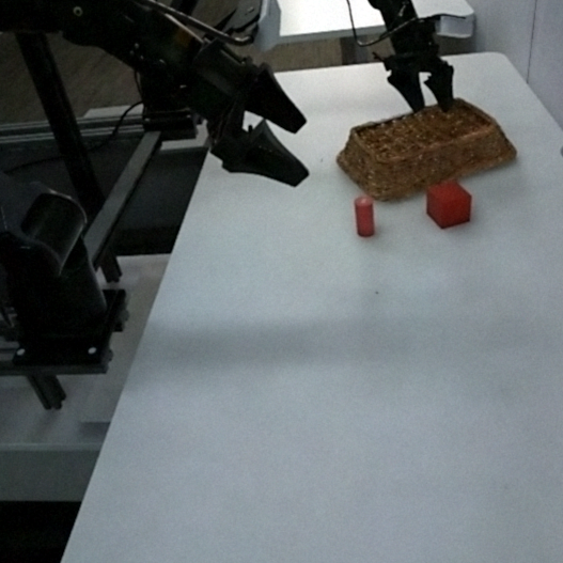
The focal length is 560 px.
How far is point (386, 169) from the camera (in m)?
0.937
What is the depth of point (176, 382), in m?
0.687
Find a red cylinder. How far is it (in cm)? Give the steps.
Location: (364, 207)
Edges: (362, 195), (366, 236)
Size in pixels = sqrt((366 - 362)^2 + (236 - 195)^2) = 41 px
True size ≈ 6.5 cm
Depth = focal length * true size / size in pixels = 560 * 6.5 / 41 = 88.8 cm
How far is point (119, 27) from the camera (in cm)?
45.7
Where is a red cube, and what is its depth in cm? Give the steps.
Location: (439, 198)
Edges: (426, 211), (472, 198)
Size in pixels = sqrt((472 - 426)^2 + (211 - 198)^2) = 48 px
True size ≈ 7.7 cm
Depth = focal length * true size / size in pixels = 560 * 7.7 / 48 = 89.8 cm
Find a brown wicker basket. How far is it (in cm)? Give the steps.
Location: (470, 124)
Edges: (344, 172), (498, 124)
Size in pixels = sqrt((498 - 344)^2 + (172 - 124)^2) = 161 px
True size ≈ 27.9 cm
Depth = focal length * true size / size in pixels = 560 * 27.9 / 161 = 97.0 cm
